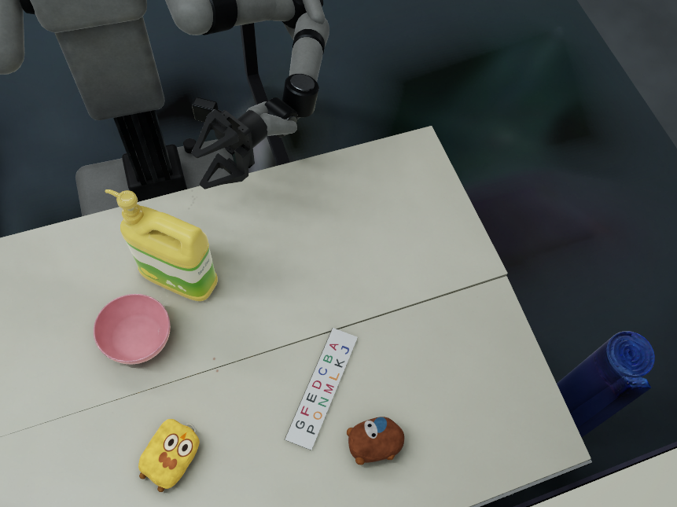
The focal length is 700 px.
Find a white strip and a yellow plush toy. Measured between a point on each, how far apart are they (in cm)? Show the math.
White strip: pixel (341, 351), depth ≈ 131.6 cm
Yellow plush toy: pixel (160, 457), depth ≈ 117.2 cm
Difference across the image ≈ 34.3 cm
Depth difference = 131.6 - 117.2 = 14.4 cm
Straight-line distance = √(difference across the image² + depth difference²) = √(34.3² + 14.4²) = 37.2 cm
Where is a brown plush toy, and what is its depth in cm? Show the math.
Pixel: (366, 449)
Edge pixels: (348, 444), (403, 434)
Size in the image = √((403 - 348)² + (444 - 434)²) = 56 px
True size ≈ 9.8 cm
Distance = focal length · true size / size in the image = 700 · 9.8 / 56 = 122.5 cm
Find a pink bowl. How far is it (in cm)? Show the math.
Pixel: (145, 323)
Edge pixels: (93, 328), (169, 328)
Size in the image = 169 - 93 = 76 px
True size ≈ 13.2 cm
Distance = focal length · true size / size in the image = 700 · 13.2 / 76 = 121.6 cm
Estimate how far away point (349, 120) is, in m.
2.498
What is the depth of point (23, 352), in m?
1.276
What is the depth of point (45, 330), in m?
1.296
